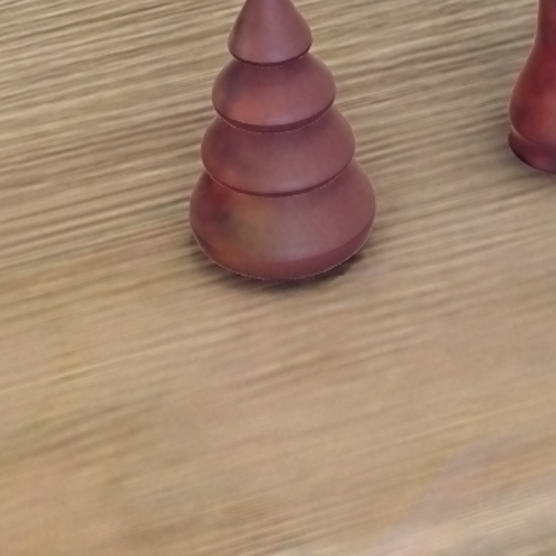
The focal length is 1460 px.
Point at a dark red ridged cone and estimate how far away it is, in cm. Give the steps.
Pixel: (276, 153)
Edge pixels: (268, 280), (312, 54)
Size in pixels = √((312 − 268)² + (280 − 54)²) = 230 px
True size ≈ 4.0 cm
Distance = focal length × true size ÷ size in pixels = 1460 × 4.0 ÷ 230 = 25.4 cm
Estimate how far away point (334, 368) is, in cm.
24.7
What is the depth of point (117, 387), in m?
0.248
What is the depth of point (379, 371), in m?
0.246
